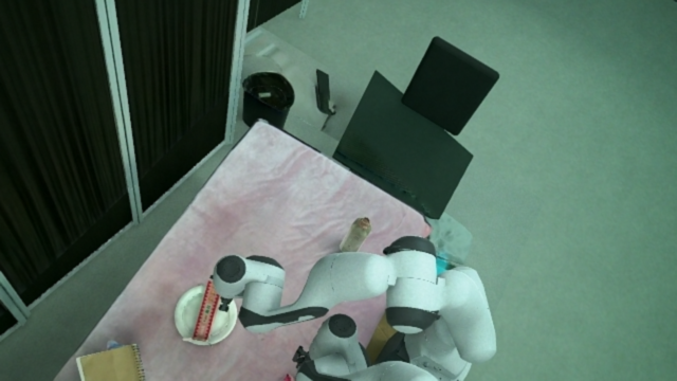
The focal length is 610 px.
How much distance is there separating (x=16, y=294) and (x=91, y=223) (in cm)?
35.1

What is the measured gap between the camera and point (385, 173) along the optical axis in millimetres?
2544

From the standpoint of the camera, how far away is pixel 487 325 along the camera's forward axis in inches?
60.53

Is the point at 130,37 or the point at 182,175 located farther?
the point at 182,175

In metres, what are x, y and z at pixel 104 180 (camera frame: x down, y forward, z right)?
(-0.035, 2.161, -0.824)

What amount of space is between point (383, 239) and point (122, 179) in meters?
0.993

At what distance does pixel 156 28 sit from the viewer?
1793 mm

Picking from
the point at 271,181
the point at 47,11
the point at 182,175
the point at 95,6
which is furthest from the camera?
the point at 182,175

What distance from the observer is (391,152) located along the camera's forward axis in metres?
2.597

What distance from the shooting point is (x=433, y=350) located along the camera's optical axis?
1789 millimetres

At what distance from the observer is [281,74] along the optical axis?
2.863 meters

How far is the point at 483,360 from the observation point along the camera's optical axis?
156.4 centimetres

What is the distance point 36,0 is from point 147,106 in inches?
28.29

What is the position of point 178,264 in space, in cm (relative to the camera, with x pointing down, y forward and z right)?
(22.3, 186.8, -48.7)

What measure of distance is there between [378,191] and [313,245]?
31.7 cm

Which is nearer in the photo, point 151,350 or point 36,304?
point 151,350

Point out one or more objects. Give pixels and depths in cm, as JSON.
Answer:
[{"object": "drink bottle", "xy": [348, 245], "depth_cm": 194.1}, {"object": "black waste bin", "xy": [267, 98], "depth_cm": 288.5}]

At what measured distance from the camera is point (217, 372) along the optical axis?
1.748 metres
